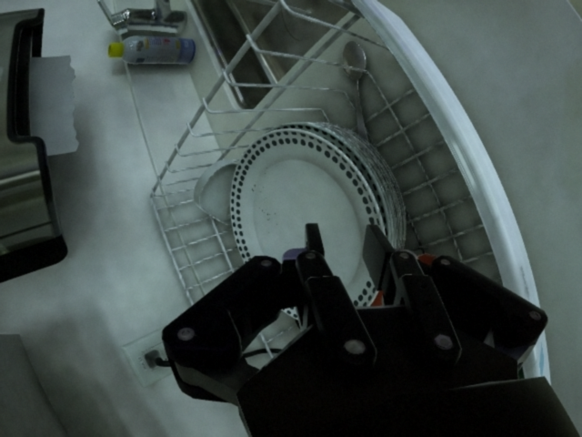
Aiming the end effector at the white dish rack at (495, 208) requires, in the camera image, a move up.
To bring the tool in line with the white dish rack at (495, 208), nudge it right.
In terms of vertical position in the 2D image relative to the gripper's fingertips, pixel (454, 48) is further up.
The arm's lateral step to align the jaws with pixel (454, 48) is 15.1 cm to the right.
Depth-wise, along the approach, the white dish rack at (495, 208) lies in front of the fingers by 1.4 cm.
